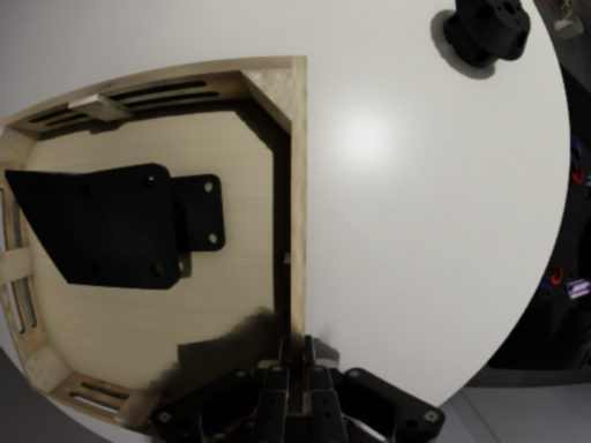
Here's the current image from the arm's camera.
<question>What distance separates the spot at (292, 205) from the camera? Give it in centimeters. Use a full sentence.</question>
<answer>The spot at (292, 205) sits 14.7cm from the camera.</answer>
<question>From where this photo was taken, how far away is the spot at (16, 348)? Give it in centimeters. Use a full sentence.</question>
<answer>The distance from the camera to the spot at (16, 348) is 16.3cm.</answer>
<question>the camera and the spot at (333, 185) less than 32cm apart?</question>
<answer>yes</answer>
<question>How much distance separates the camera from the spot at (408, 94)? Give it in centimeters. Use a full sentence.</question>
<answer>Seen from the camera, the spot at (408, 94) lies at a depth of 18.9cm.</answer>
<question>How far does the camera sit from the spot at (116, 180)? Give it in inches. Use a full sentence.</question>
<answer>The camera is separated from the spot at (116, 180) by 4.2in.</answer>
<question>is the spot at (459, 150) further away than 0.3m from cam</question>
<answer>no</answer>
